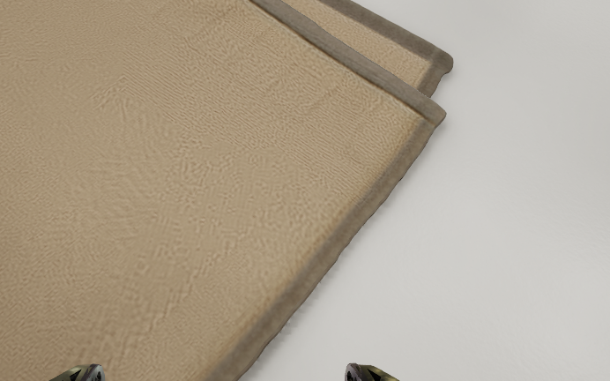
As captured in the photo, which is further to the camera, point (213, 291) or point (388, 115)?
point (388, 115)

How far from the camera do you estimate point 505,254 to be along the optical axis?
306 millimetres

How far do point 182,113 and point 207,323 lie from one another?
12.0cm

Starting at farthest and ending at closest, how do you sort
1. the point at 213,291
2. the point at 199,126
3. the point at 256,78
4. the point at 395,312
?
the point at 256,78 > the point at 199,126 > the point at 395,312 > the point at 213,291

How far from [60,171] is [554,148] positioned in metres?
0.282

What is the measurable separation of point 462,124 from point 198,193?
16.8 centimetres

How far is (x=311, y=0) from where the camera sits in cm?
38.1

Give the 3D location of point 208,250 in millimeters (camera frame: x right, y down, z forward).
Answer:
(-46, 28, 264)

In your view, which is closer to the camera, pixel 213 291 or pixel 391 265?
pixel 213 291

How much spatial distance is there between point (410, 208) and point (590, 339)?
4.10 inches

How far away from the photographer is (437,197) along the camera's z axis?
12.48 inches

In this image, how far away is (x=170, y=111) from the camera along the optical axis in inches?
11.96

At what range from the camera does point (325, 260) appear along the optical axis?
0.274m

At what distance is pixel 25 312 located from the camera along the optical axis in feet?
0.748

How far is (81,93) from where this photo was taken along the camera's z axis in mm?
297

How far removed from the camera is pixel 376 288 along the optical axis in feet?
0.913

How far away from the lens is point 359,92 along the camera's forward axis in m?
0.341

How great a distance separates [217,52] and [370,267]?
156mm

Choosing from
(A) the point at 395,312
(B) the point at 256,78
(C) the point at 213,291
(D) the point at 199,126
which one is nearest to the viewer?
(C) the point at 213,291

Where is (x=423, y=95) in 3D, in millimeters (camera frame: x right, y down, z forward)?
(69, -56, 349)

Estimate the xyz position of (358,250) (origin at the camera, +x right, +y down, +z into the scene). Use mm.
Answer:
(26, 30, 288)

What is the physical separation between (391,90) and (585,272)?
142 mm
